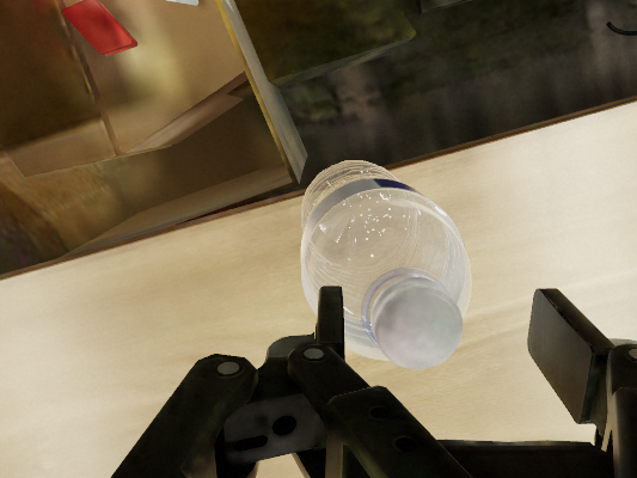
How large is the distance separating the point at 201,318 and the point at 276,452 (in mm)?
266

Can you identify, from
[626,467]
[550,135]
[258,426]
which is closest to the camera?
[626,467]

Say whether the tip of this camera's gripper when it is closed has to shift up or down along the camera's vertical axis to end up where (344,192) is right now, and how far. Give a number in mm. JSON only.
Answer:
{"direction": "up", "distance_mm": 41}

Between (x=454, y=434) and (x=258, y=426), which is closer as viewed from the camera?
(x=258, y=426)

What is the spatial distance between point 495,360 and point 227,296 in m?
0.190

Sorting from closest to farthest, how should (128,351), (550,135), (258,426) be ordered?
(258,426), (550,135), (128,351)

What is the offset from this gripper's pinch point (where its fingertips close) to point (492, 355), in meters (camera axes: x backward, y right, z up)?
(-0.211, 0.085, -0.059)

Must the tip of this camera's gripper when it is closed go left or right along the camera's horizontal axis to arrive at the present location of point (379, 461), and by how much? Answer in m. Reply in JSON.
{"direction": "left", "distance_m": 0.027}

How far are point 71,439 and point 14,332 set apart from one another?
0.086 m

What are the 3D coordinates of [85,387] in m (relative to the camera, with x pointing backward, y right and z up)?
(-0.389, -0.162, -0.103)

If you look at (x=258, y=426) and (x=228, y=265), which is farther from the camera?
(x=228, y=265)

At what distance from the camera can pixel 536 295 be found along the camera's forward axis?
0.166 m

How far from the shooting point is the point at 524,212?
36.5cm

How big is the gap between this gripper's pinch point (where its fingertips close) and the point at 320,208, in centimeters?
8.0

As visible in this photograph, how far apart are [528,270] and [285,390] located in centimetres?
29.3

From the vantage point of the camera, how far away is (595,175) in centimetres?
36.0

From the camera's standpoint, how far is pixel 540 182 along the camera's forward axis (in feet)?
1.184

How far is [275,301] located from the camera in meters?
0.377

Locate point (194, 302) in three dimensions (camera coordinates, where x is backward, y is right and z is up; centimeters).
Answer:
(-37.6, -8.4, -4.3)

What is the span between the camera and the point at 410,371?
388 millimetres

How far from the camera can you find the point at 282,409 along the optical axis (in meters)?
0.119

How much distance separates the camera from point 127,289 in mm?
374

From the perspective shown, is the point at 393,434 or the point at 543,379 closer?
the point at 393,434

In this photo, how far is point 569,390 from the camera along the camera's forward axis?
0.143 metres

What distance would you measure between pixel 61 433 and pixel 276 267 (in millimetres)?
196

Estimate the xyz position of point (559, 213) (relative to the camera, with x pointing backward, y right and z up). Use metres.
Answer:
(-0.365, 0.159, 0.017)

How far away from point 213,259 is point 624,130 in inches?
10.95
